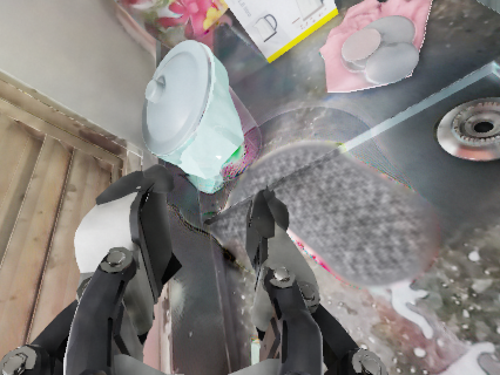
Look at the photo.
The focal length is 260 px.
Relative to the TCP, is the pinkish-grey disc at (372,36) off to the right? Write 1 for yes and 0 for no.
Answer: 1
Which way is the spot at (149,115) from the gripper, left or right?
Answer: left
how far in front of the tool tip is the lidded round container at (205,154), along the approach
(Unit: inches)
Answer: 9.3 inches
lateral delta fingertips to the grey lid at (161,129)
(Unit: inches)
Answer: left by 3.6 inches
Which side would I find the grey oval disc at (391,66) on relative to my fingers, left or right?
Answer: right
